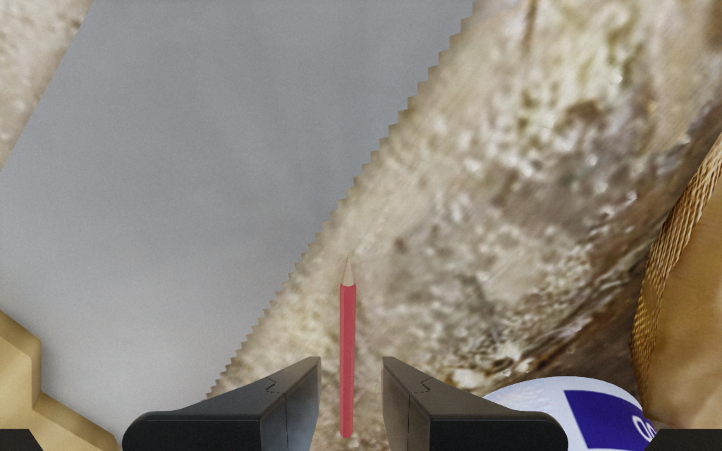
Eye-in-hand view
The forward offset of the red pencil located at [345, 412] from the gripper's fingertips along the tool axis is 4.0 cm.
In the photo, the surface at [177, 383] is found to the left of the gripper.
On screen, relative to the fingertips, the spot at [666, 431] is lower.
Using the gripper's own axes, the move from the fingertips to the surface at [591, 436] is 9.1 cm to the right, 3.9 cm down and 1.4 cm forward.
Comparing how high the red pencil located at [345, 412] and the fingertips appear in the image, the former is lower.
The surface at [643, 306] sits 10.9 cm from the gripper's fingertips.
